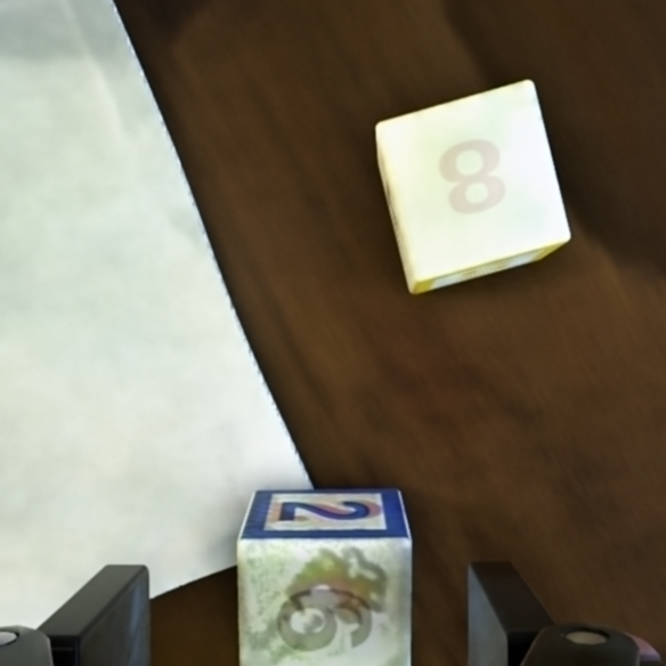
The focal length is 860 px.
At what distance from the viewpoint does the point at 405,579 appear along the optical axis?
0.486 ft

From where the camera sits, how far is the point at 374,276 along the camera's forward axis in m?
0.182

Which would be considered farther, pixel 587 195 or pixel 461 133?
pixel 587 195

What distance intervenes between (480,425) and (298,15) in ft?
0.310

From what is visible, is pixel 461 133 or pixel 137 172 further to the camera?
pixel 137 172

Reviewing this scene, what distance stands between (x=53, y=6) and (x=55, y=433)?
3.50 inches

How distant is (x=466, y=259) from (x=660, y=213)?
5.4 centimetres

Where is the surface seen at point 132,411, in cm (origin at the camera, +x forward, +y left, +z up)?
(17.9, 4.2, -1.6)

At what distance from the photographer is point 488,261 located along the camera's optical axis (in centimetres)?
15.0

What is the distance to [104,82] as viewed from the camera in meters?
0.181

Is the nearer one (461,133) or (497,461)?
(461,133)

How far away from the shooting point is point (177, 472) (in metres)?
0.179

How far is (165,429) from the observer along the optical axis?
0.587 ft

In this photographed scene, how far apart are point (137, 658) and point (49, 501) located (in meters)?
0.058

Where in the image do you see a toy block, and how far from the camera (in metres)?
[317, 579], 0.148 metres

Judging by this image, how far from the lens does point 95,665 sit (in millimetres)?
112

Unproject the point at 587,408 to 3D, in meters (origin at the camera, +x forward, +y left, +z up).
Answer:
(0.179, -0.054, -0.016)

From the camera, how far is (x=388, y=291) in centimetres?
18.1
